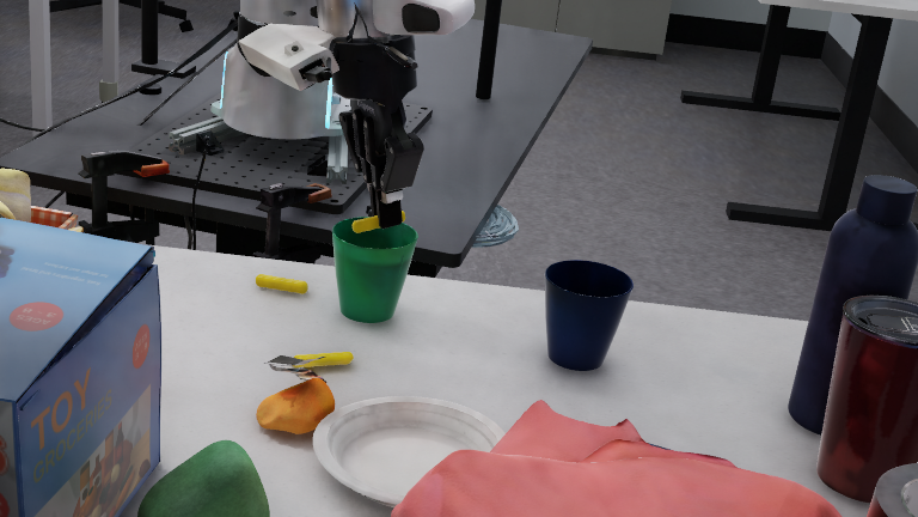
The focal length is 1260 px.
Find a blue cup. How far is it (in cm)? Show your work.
Location: (581, 333)
Edge pixels: (589, 260), (589, 370)
Apparent size = 370 - 260 = 110 px
True size ≈ 10.3 cm
Depth = focal length * true size / apparent size = 1260 * 10.3 / 110 = 118.0 cm
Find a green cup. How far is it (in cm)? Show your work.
Location: (360, 280)
Edge pixels: (334, 269), (408, 269)
Apparent size = 408 - 334 = 74 px
True size ≈ 6.8 cm
Depth = focal length * true size / apparent size = 1260 * 6.8 / 74 = 115.8 cm
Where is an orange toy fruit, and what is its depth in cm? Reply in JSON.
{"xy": [275, 414], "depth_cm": 98.0}
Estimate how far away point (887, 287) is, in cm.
101.4
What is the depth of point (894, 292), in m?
1.02
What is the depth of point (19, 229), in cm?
86.0
